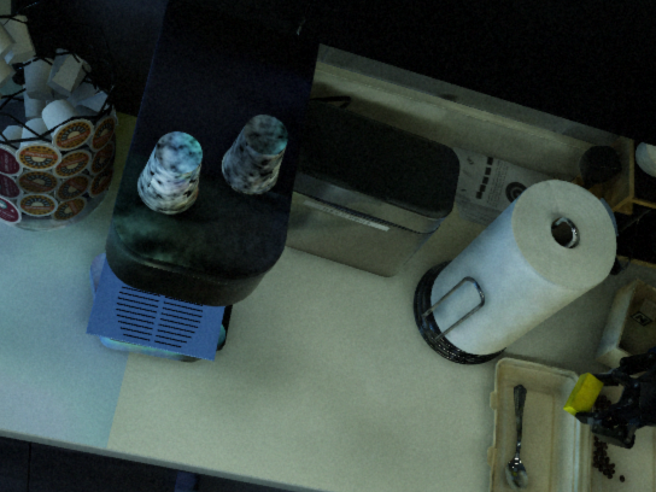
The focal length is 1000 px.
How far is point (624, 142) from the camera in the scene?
149.8 cm

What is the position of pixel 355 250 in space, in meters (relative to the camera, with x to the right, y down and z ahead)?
(0.040, 0.006, 1.447)

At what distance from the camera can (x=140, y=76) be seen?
1.389m

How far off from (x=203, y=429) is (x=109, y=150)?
0.390 metres

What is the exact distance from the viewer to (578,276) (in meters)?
1.223

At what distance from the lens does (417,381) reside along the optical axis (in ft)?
4.792

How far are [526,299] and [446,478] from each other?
0.313 m

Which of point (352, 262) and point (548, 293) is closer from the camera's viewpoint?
point (548, 293)

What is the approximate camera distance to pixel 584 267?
1231 millimetres

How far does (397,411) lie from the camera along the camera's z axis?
143.4 centimetres

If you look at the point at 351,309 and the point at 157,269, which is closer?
the point at 157,269

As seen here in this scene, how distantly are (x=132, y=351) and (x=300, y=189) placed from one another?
31.4 cm

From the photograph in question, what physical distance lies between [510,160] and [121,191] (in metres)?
0.763

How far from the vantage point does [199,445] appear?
1339 mm

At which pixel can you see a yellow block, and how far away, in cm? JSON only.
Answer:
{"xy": [586, 388], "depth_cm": 140.7}

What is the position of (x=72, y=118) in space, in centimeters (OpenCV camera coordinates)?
(-29.4, -14.7, 117.4)

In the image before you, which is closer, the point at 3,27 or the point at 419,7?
the point at 419,7

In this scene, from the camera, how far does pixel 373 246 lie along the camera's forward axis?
1425 mm
